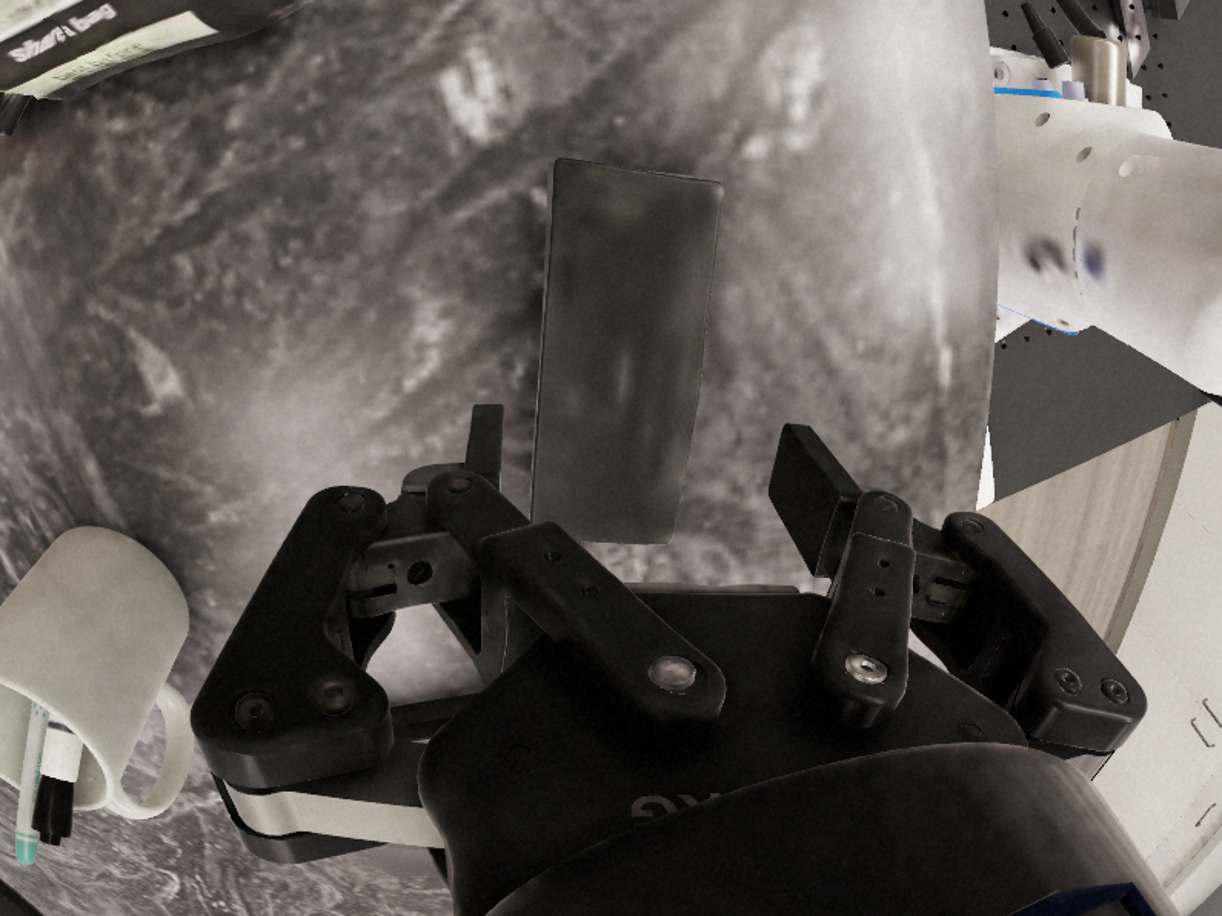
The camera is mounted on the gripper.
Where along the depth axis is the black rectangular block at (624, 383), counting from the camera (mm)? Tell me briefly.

Somewhere near 205 millimeters.

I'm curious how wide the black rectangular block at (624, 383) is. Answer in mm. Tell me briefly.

Around 49 millimeters across.

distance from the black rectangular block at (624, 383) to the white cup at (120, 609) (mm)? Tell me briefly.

Roughly 210 millimeters.

